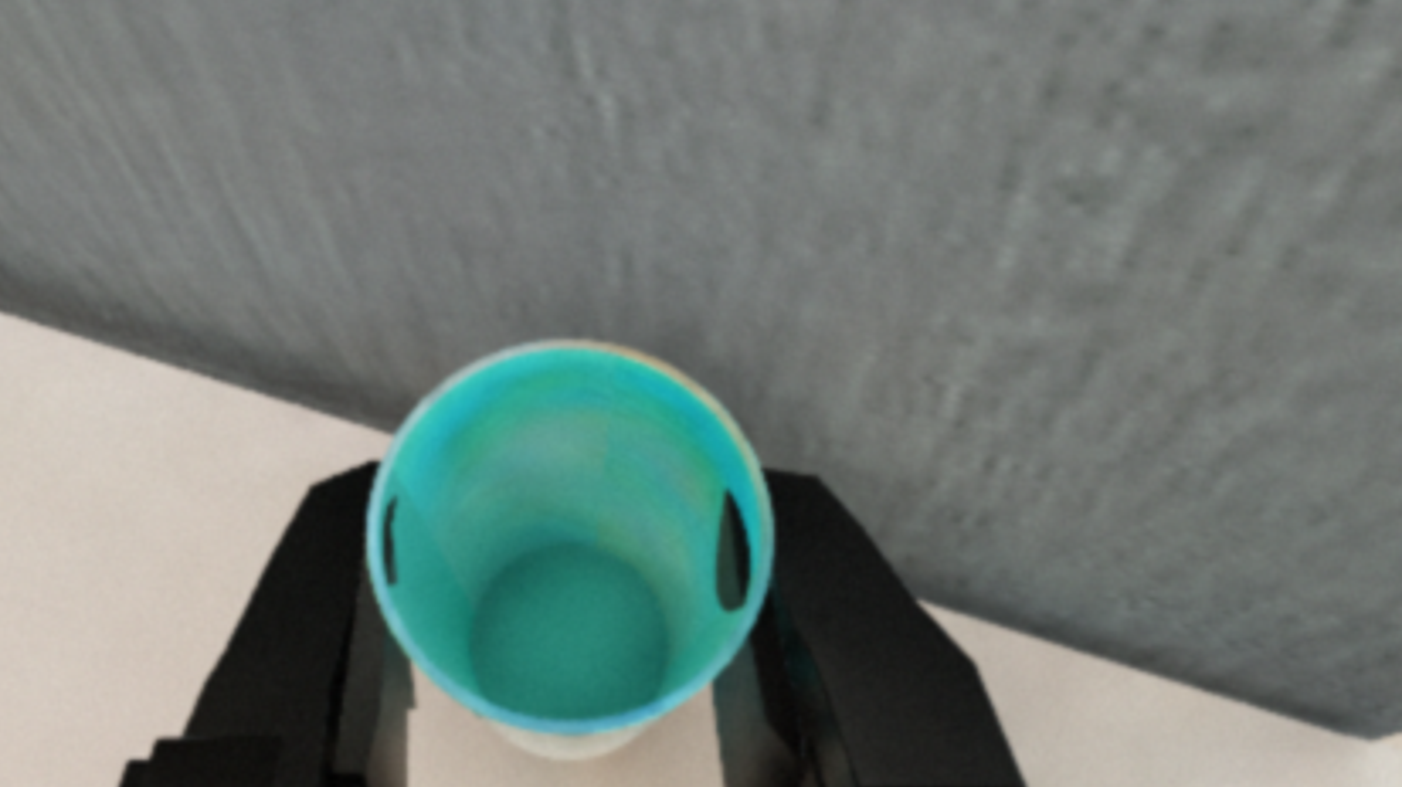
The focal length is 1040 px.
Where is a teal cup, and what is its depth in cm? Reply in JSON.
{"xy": [544, 496], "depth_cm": 14.0}
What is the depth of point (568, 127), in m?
0.117
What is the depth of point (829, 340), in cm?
13.4
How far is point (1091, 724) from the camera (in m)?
0.176
